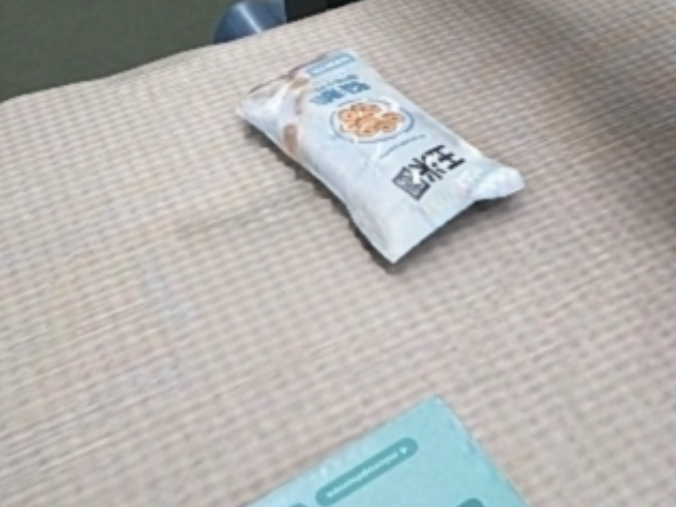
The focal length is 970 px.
The picture puts the spot at x=210, y=52 at a depth of 74.9 centimetres.
The z-distance from the camera to the spot at x=232, y=33 is 137.4 centimetres.
Judging by eye, the snack bag at pixel x=379, y=159 is 60.2 centimetres from the camera.
Measured in 3D, the distance from the snack bag at pixel x=379, y=159 to the spot at x=232, y=33 is 83.3 centimetres.
In camera coordinates, the spot at x=185, y=495 has a depth of 50.1 centimetres.
Between the spot at x=602, y=159 and the spot at x=413, y=381, the one lying at greater depth is the spot at x=602, y=159.
